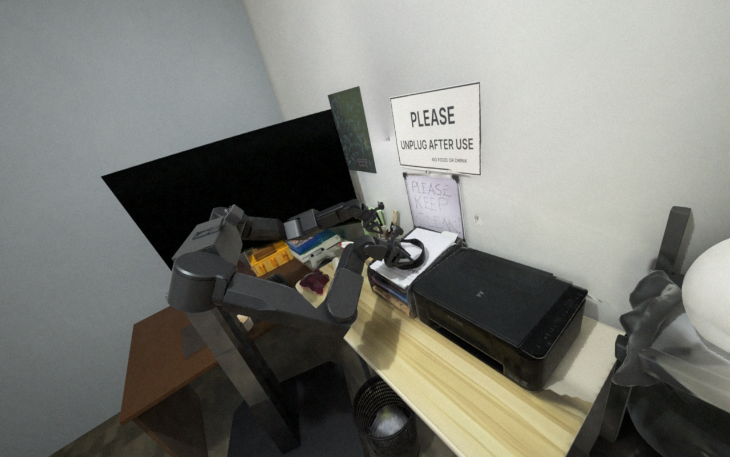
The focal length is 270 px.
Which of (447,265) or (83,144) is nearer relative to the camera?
(447,265)

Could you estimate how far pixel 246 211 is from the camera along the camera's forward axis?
1581 millimetres

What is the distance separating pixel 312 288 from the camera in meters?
1.363

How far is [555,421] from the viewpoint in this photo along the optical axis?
0.658m

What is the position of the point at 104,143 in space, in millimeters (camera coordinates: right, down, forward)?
(-1513, -491, 1582)

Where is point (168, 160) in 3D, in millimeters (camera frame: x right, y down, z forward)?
(-995, -342, 1382)

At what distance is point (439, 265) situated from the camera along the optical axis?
104.4cm

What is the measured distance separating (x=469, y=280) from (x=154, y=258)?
78.99 inches

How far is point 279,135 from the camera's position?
141.1cm

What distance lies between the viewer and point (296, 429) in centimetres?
123.6

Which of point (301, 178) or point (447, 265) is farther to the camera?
point (301, 178)

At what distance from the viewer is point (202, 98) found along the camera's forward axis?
180.1 cm

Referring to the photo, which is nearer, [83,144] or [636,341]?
[636,341]

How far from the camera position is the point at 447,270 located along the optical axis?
39.58 inches

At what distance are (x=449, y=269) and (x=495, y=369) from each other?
344mm

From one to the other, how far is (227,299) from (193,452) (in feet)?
4.271

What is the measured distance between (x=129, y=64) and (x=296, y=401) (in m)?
2.093
